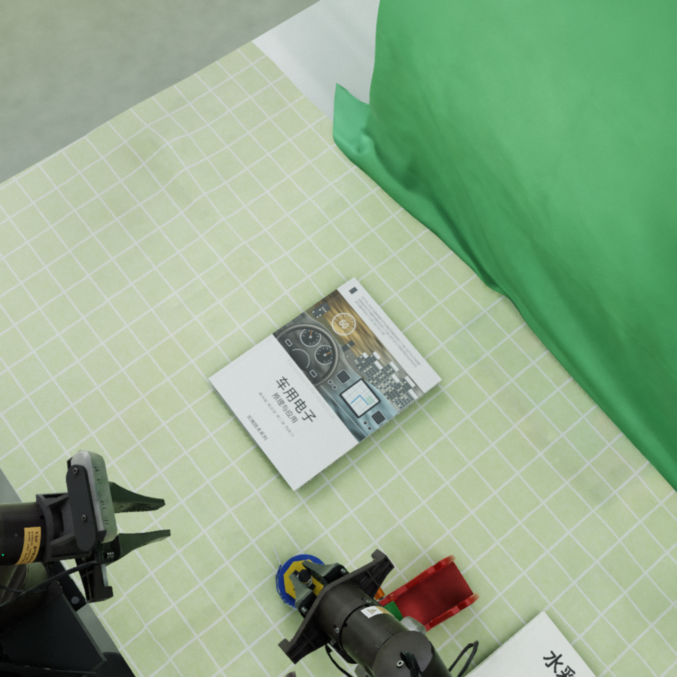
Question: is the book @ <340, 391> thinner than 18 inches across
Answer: yes

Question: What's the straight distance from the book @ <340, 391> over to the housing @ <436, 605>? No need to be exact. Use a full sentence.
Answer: The estimated distance from the housing @ <436, 605> to the book @ <340, 391> is 11 inches.

